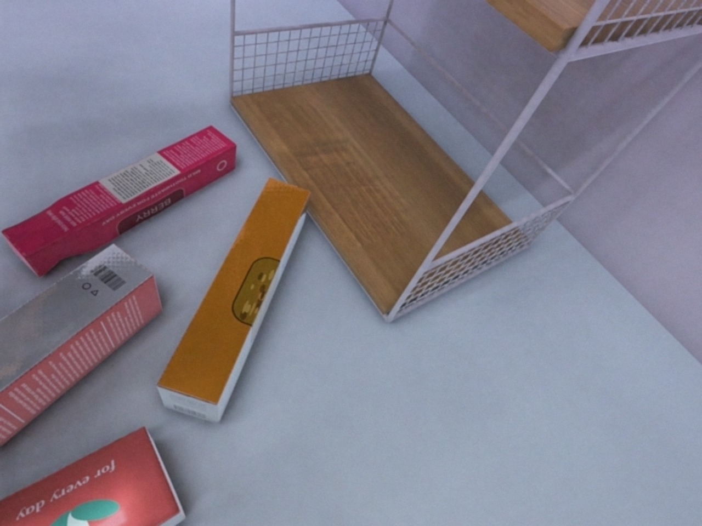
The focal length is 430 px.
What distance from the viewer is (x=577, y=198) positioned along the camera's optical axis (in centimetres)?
46.9

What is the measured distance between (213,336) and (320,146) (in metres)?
0.248

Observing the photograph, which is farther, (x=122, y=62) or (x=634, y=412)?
(x=122, y=62)

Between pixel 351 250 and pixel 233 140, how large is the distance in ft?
0.590

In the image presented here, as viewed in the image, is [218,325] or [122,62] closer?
[218,325]

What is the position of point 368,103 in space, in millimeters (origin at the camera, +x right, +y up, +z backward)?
(21, 190, -513)

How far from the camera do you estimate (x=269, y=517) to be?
0.873 ft

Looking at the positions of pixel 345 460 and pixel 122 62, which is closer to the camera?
pixel 345 460

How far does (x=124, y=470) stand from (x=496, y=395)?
0.877 feet

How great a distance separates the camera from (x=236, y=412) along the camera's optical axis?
29.6cm

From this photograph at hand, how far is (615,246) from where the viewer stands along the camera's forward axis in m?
0.454

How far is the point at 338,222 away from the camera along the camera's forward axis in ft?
1.299

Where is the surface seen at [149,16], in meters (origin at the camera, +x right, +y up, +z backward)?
(-0.249, 0.307, -0.535)

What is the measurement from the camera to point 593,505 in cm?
31.8

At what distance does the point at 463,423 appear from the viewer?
33.0 centimetres

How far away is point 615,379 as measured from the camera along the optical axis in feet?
1.269

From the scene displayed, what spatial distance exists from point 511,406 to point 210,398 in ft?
0.769
